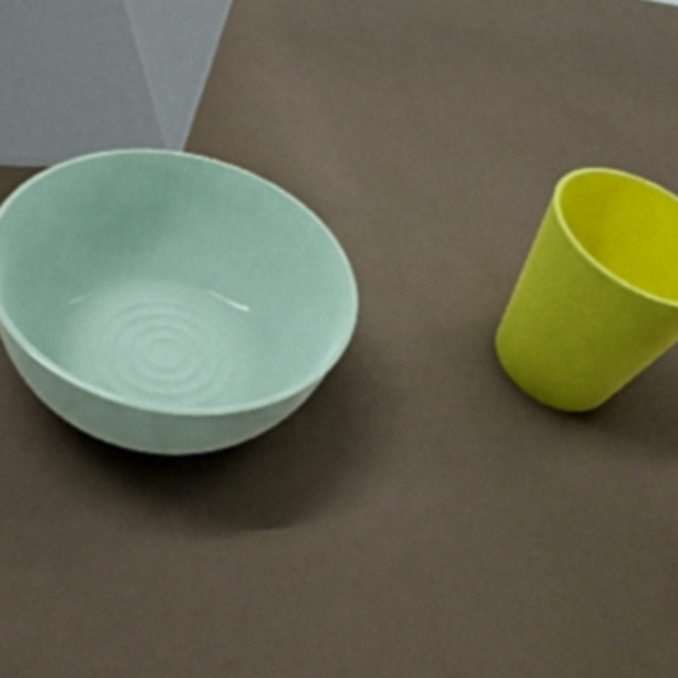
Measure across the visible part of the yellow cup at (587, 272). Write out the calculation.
Real size ≈ 7.0 cm
Edges: (543, 219), (657, 357)
Apparent size = √((657 - 543)² + (357 - 219)²) = 179 px
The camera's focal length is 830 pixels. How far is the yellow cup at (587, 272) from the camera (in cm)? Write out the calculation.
Depth = focal length · real size / apparent size = 830 · 7.0 / 179 = 32.5 cm
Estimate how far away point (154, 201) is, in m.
0.317
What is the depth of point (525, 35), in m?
0.599
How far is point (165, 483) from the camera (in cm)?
27.5
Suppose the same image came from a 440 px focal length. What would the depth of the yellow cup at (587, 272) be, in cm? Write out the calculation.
Depth = focal length · real size / apparent size = 440 · 7.0 / 179 = 17.2 cm
